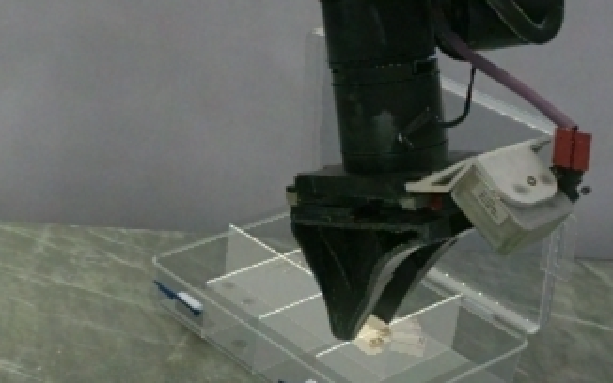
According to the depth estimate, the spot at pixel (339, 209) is 71.2 centimetres from the camera.
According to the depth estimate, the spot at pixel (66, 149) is 95.9 centimetres from the camera.
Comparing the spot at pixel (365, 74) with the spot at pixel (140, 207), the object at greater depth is the spot at pixel (140, 207).
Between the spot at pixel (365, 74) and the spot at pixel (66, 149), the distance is 33.7 centimetres.
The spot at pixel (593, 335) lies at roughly 89.5 centimetres from the camera.
